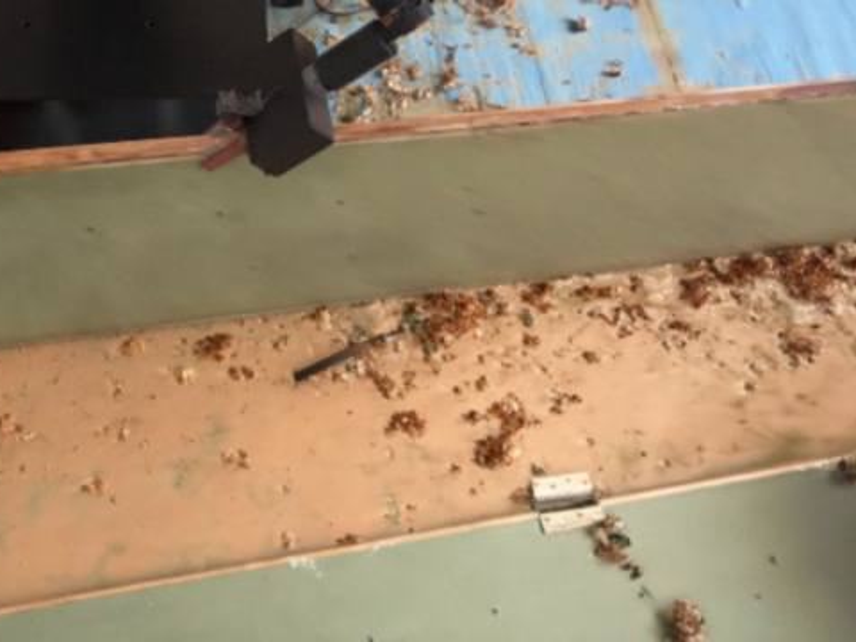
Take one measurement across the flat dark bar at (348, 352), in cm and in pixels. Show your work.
Physical size ≈ 18.8 cm
Edges: (294, 378), (402, 327)
Apparent size = sqrt((402 - 294)^2 + (378 - 327)^2) = 119 px
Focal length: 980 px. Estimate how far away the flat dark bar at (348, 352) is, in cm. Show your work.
Distance from the camera = focal length * physical size / apparent size = 980 * 18.8 / 119 = 154.8 cm
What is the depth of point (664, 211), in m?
1.49
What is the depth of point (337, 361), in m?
1.48
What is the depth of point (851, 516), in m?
1.45
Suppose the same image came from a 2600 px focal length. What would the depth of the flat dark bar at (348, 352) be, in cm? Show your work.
Distance from the camera = focal length * physical size / apparent size = 2600 * 18.8 / 119 = 410.8 cm
